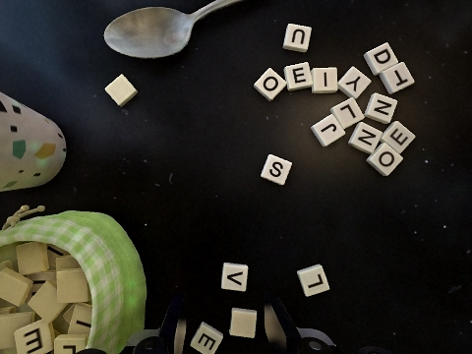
**Question:** What left/right and up/down correction puts the silver spoon at (166, 36) dead ahead of the jaws?
**Answer:** Just 0.044 m to the left and 0.190 m up.

**Question:** By how much, and which way, is the tile at (28, 339) off to the side of the gripper?
**Answer:** Something like 0.117 m to the left.

**Question:** For point (241, 111), what's the left/right correction for the gripper?
**Answer:** 0.015 m to the right or so.

**Question:** what's the side-to-side gap from the fingers to point (185, 196)
**Answer:** Roughly 0.029 m to the left.

**Question:** What would it take, sideways and vertically, for the arm to point at point (384, 111)?
**Answer:** Roughly 0.123 m to the right and 0.127 m up.

**Question:** distance camera point (185, 196)
**Answer:** It's roughly 0.165 m from the lens.

**Question:** what's the forward distance to the tile at (28, 339) from the fingertips along the tool axis
**Answer:** The tile at (28, 339): 0.005 m.

**Question:** How far away does the silver spoon at (166, 36) sit from the point where this was shot?
**Answer:** Depth: 0.169 m.

